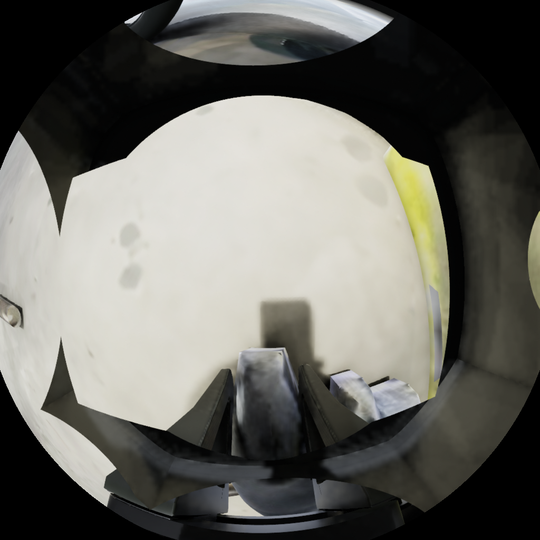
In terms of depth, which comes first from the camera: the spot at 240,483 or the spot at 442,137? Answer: the spot at 442,137
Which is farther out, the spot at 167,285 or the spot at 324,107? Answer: the spot at 324,107
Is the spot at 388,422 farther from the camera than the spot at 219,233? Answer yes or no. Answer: no
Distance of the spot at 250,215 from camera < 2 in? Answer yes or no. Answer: no
